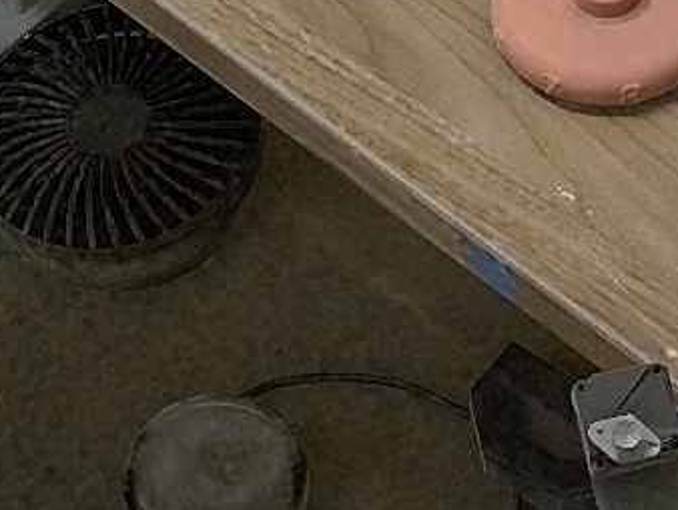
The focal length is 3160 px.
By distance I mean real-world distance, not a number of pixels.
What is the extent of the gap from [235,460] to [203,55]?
0.850m

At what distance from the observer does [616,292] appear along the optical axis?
1.103 metres

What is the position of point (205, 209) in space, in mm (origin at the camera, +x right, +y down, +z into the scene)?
(-90, -30, 2128)

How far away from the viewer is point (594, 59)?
1.142 m

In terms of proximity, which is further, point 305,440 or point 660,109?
point 305,440

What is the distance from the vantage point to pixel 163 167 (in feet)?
7.150

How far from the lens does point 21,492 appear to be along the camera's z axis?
209.7 centimetres

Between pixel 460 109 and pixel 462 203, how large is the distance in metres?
0.043

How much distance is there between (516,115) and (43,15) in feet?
3.898

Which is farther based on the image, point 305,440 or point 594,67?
point 305,440

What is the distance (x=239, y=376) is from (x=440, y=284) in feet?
0.506

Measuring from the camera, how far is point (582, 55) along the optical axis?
3.752ft

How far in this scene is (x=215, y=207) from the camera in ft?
6.988

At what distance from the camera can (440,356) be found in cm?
213.9

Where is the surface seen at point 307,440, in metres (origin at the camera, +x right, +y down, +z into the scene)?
(-0.021, 0.124, 2.106)

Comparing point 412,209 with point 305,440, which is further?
point 305,440

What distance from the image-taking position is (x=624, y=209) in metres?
1.124
